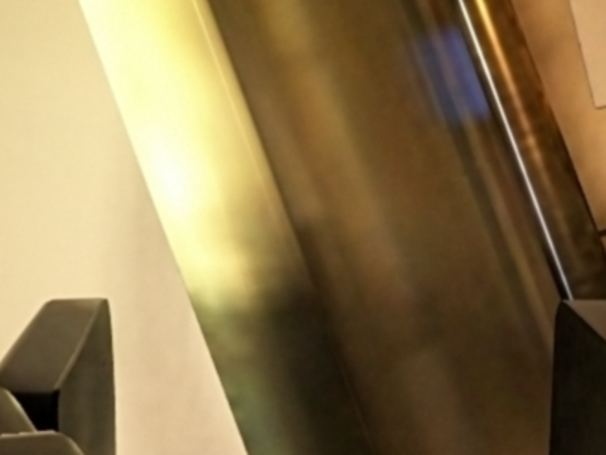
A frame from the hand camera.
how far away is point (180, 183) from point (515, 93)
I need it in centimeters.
I'd say 9.9cm.
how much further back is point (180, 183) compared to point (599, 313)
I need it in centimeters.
Point (180, 183) is 5.1cm farther back.
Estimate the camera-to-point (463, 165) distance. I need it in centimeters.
The camera is 28.7cm from point (463, 165).
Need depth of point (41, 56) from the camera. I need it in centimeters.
Approximately 38.7cm.
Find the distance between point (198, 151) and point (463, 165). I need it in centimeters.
My estimate is 12.4cm.
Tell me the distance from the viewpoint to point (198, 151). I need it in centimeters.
I'd estimate 17.5cm.
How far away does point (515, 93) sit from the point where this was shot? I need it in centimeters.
It's 25.2cm away.
